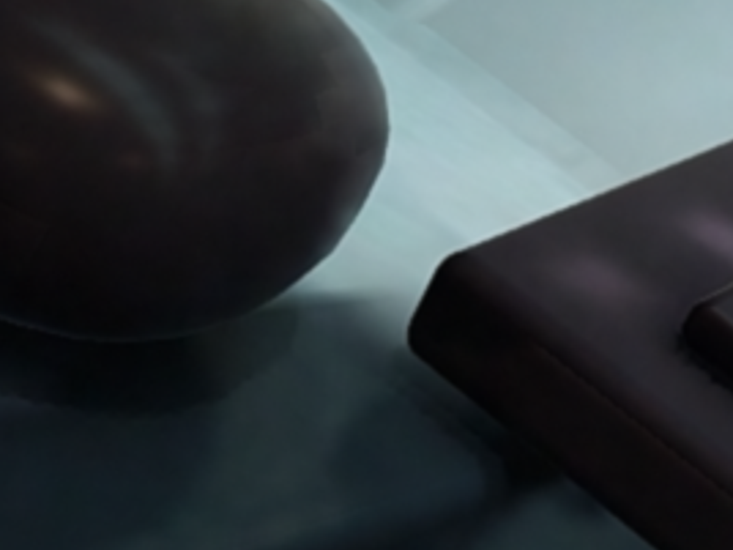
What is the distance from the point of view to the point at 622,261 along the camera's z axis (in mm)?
227

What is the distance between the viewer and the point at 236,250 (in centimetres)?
16.8

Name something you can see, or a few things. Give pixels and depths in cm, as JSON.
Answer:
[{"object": "computer mouse", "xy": [31, 31], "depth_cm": 15.9}]

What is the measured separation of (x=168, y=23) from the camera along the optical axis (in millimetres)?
167

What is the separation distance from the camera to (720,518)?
0.201m

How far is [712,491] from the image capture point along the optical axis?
201 millimetres

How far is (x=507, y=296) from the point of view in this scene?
0.695 ft

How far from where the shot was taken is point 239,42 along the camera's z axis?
17.2 cm

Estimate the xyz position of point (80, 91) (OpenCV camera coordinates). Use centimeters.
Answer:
(-2.2, -1.4, 15.8)

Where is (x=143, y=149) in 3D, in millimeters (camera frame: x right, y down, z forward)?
(-17, -10, 159)

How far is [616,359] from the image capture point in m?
0.209
